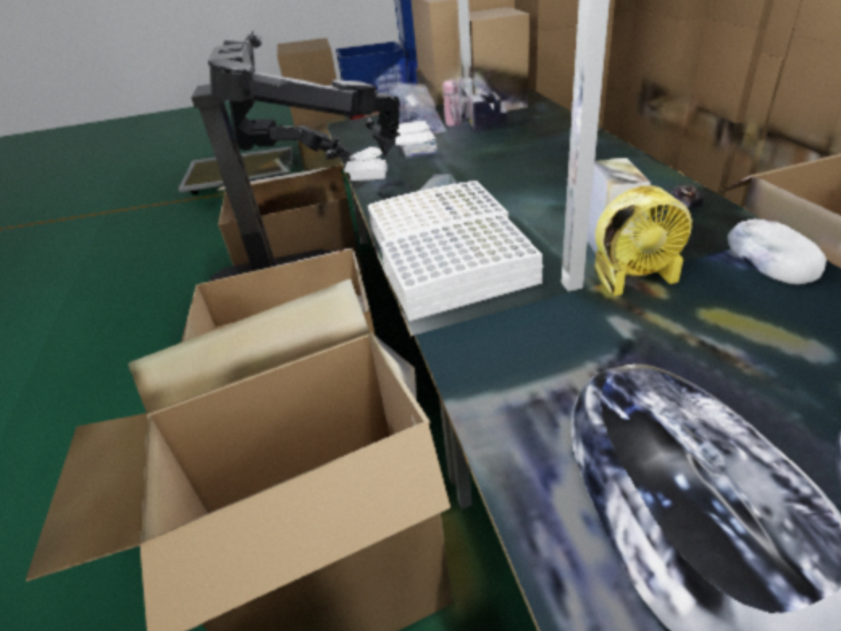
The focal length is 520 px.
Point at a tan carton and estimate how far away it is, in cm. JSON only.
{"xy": [489, 57], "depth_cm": 260.5}
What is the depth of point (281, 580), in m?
0.89
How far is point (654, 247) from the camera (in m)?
1.39
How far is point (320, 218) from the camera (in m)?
2.65
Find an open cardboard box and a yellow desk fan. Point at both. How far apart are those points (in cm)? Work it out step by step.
Open cardboard box: at (255, 423), depth: about 130.6 cm
Yellow desk fan: at (617, 225), depth: about 133.3 cm
Offset across the image: about 103.5 cm
Depth offset = 133.3 - 130.6 = 2.7 cm
Straight-line distance = sqrt(offset across the image^2 + depth offset^2) = sqrt(103.5^2 + 2.7^2) = 103.5 cm
